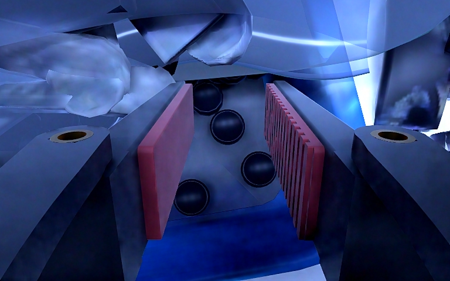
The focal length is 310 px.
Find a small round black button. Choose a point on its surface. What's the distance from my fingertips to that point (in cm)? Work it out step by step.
Where the fingertips would meet: at (229, 110), depth: about 12.4 cm
Small round black button: at (228, 131), depth: about 14.4 cm
Forward = object depth - fingertip depth = 14.4 - 12.4 = 2.0 cm
Right of the fingertips: about 0.0 cm
Down from the fingertips: about 0.8 cm
Distance = sqrt(forward^2 + right^2 + down^2) = sqrt(2.0^2 + 0.0^2 + 0.8^2) = 2.2 cm
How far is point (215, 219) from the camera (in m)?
0.142
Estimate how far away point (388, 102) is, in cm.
14.6
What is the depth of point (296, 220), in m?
0.069
